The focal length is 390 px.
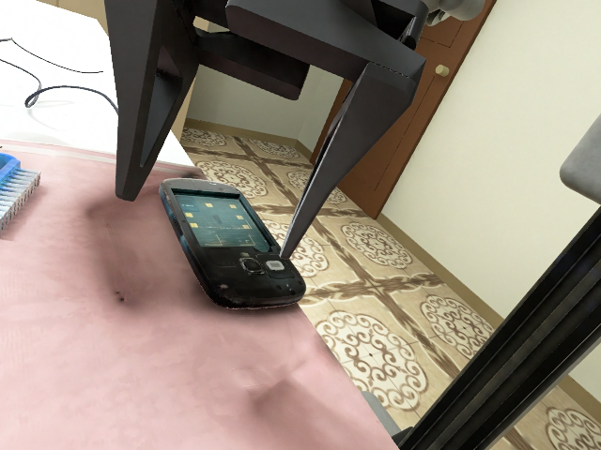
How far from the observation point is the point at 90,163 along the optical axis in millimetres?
256

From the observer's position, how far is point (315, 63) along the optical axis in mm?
146

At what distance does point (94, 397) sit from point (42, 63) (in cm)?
40.6

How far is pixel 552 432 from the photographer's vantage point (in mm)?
1467

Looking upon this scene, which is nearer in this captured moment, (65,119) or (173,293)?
(173,293)

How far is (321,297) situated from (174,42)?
1.546m

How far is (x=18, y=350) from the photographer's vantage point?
0.136 meters

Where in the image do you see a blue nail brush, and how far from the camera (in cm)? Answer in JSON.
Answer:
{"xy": [7, 181], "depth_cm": 20.0}

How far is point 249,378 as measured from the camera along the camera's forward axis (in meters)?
0.163

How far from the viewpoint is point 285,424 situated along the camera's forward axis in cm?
15.1

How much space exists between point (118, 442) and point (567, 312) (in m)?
0.600

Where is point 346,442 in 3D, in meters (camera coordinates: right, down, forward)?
(0.018, 0.087, 0.154)

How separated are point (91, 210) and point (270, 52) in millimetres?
134

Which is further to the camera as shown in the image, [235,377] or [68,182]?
[68,182]

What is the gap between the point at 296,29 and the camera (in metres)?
0.128

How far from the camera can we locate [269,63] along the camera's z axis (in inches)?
6.89

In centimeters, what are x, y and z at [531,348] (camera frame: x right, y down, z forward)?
(34.2, 18.2, 57.0)

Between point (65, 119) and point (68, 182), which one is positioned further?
point (65, 119)
